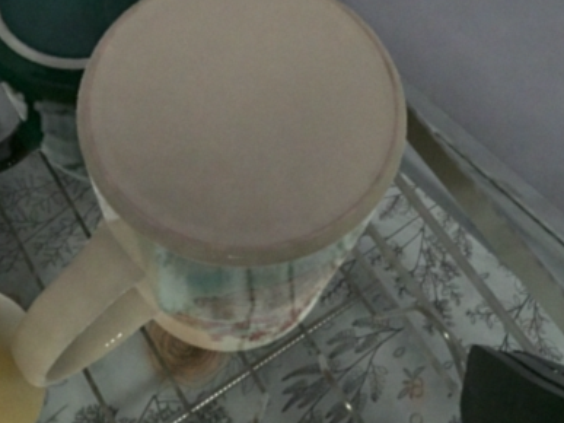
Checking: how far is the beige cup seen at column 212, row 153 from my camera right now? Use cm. It's 11.8 cm away.
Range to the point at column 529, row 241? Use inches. Maybe 13.3 in.
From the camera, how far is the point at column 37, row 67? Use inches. Maybe 6.9 in.
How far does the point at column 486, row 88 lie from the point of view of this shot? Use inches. The point at column 486, row 88 sits about 12.8 in away.
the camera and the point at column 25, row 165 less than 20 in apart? yes
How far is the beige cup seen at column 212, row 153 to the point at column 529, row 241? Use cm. Straight line: 27.0 cm.
